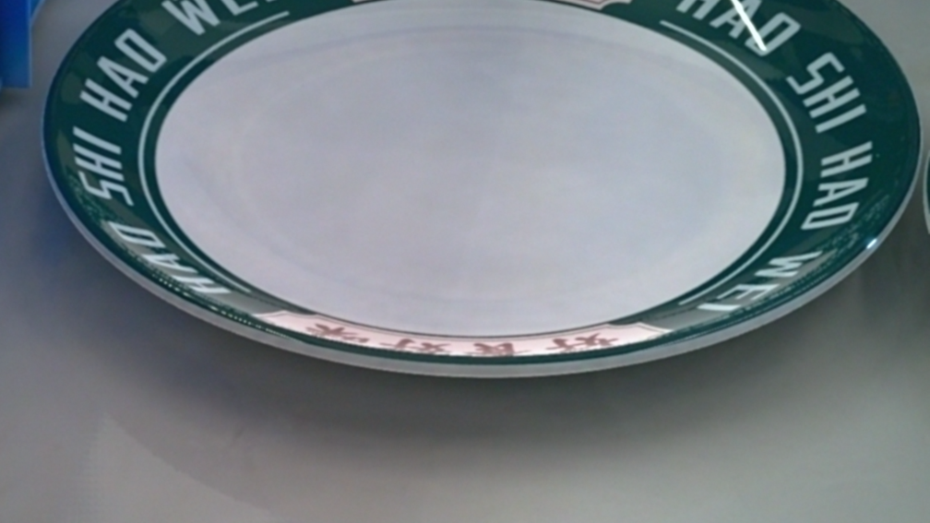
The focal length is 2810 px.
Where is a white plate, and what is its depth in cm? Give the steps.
Location: (421, 143)
Endpoints: (44, 158), (921, 158)
Size in the image = 921 − 44 = 877 px
Physical size ≈ 17.7 cm
Depth = focal length × physical size / size in the image = 2810 × 17.7 / 877 = 56.7 cm
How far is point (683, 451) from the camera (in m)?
0.52
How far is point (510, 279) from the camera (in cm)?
55.5
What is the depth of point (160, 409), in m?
0.54
